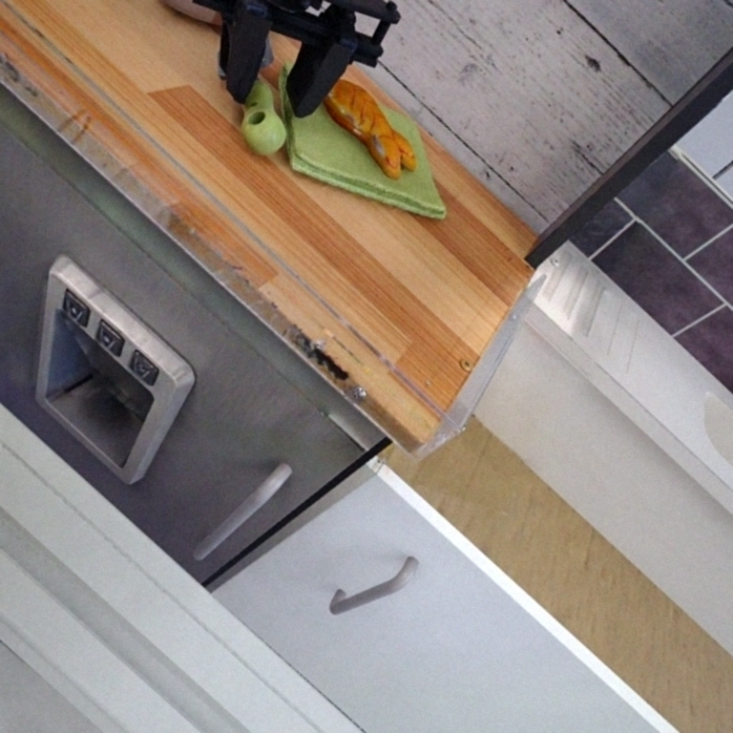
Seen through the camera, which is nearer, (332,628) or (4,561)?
(4,561)

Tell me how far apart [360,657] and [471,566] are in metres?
0.252

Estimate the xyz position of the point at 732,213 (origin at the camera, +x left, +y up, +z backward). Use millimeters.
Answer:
(-265, 111, -381)

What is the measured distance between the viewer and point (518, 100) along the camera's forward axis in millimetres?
375

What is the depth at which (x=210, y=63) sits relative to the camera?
1.036 ft

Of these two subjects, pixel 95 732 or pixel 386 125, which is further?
pixel 386 125

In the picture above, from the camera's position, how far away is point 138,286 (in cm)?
31.8

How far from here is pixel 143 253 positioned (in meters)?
0.299

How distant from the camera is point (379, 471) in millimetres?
373

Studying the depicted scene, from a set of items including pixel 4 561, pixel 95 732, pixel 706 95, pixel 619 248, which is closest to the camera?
pixel 4 561

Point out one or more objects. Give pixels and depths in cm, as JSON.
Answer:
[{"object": "green handled utensil", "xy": [271, 136], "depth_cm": 28.0}]

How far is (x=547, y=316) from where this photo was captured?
0.360m

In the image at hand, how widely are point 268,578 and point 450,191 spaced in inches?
16.65

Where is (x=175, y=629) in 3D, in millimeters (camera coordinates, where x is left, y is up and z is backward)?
(58, -79, -159)

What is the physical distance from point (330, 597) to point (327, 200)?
0.380 metres

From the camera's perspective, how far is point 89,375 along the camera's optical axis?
470 mm

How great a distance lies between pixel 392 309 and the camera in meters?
0.282

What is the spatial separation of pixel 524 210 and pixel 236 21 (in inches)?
9.87
